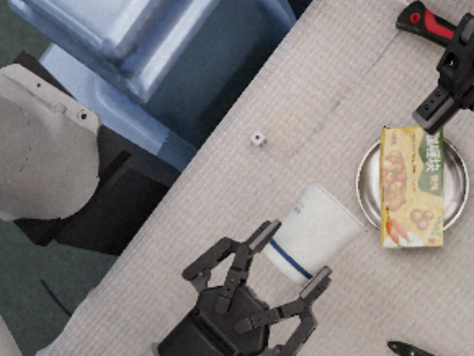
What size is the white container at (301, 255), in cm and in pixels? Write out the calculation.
Physical size ~ 8.3 cm
Edge pixels: (278, 267), (341, 204)
Size in the image = sqrt((341 - 278)**2 + (267 - 204)**2) = 89 px
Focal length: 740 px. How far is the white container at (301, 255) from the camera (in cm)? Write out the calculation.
Depth = focal length * physical size / size in the image = 740 * 8.3 / 89 = 69.0 cm
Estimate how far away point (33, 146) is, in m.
0.830
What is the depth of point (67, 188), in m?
0.918
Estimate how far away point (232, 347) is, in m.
0.699
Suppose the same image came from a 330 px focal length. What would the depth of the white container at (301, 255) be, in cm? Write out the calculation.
Depth = focal length * physical size / size in the image = 330 * 8.3 / 89 = 30.8 cm
